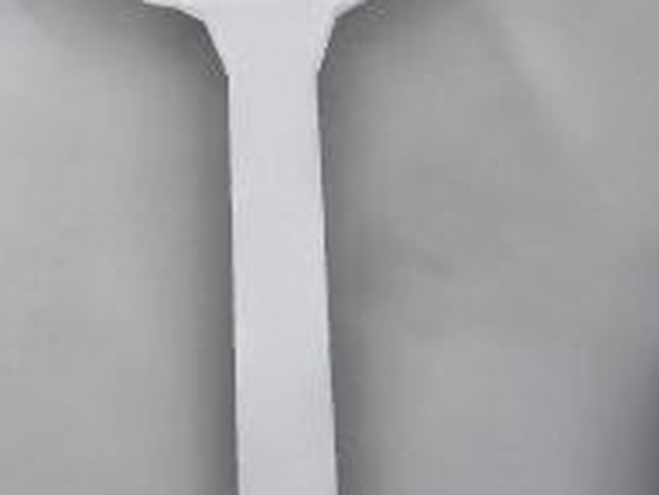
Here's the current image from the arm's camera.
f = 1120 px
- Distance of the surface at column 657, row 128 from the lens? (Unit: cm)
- 17.8 cm
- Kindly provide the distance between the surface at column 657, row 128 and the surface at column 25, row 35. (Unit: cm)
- 10.3 cm
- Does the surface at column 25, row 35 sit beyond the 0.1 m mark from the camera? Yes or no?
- yes
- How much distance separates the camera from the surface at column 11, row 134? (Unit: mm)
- 177 mm
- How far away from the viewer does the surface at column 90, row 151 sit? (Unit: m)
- 0.176 m
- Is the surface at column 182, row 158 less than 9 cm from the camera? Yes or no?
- no
